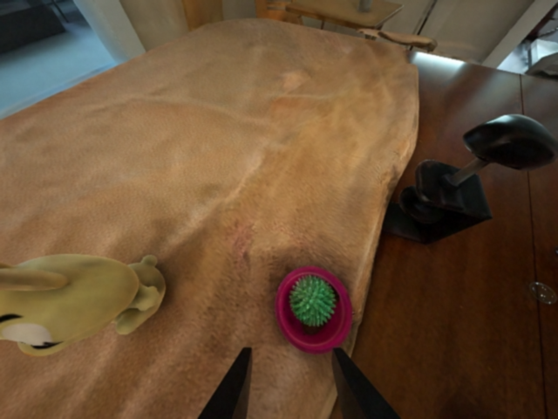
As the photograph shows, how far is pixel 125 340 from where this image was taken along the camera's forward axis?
0.152 m

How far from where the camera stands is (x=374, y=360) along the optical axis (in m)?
0.148

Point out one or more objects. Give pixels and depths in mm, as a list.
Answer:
- green spiky ball [317, 296]: 136 mm
- bunny toy [35, 319]: 81 mm
- black clamp [424, 210]: 169 mm

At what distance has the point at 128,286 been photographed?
0.109 meters

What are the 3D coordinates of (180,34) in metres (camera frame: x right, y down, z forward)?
(-0.697, -1.242, 1.238)

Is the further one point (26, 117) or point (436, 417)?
point (26, 117)

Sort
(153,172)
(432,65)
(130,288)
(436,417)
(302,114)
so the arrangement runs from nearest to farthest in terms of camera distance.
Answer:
1. (130,288)
2. (436,417)
3. (153,172)
4. (302,114)
5. (432,65)

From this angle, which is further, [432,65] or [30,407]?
[432,65]

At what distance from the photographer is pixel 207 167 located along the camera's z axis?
24.8 centimetres

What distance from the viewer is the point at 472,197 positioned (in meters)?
0.145

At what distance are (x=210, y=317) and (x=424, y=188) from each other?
0.217 meters

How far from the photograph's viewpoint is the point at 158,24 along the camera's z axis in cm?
111.3

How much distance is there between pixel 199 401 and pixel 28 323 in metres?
0.121

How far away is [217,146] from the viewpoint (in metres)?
0.266

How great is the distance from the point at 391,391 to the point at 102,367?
0.236 meters

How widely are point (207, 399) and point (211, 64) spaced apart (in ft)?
1.812

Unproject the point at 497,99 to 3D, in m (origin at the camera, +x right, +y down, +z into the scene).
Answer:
(0.419, -0.210, 0.334)

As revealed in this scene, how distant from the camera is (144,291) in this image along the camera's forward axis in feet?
0.418
